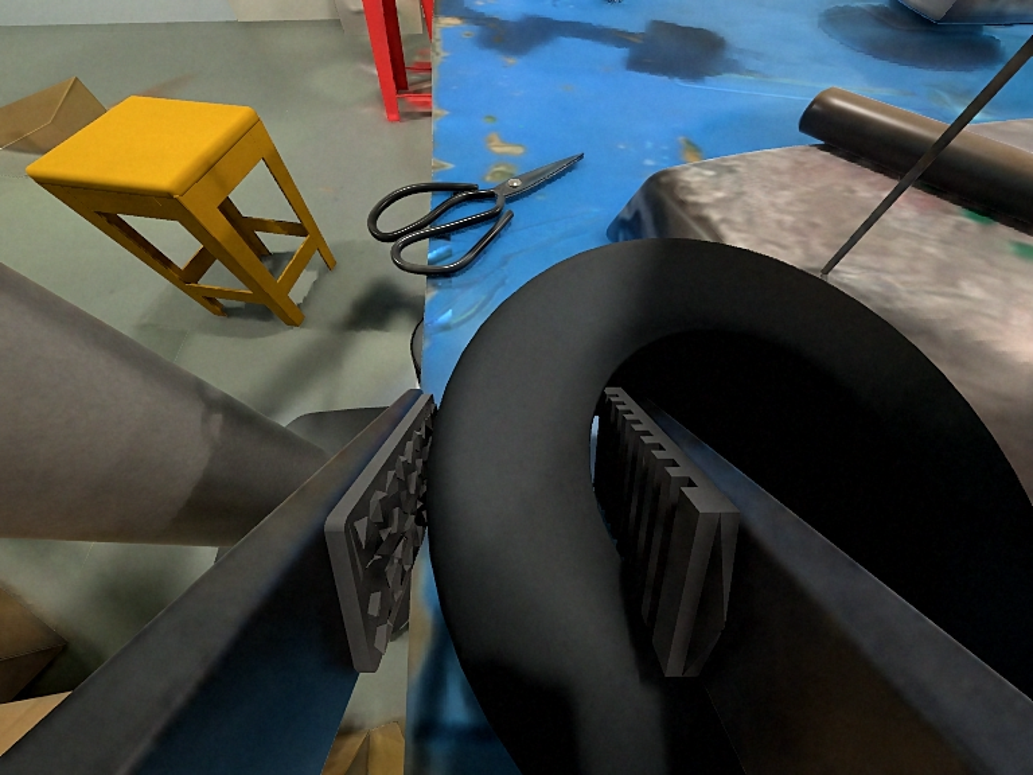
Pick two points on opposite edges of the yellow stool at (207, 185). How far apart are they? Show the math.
Actual size: about 48.6 cm
Edges: (148, 266), (259, 116)
Apparent size = sqrt((259 - 148)^2 + (266 - 116)^2) = 187 px
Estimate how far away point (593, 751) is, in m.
0.042
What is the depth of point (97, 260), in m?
1.193
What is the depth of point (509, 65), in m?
0.378
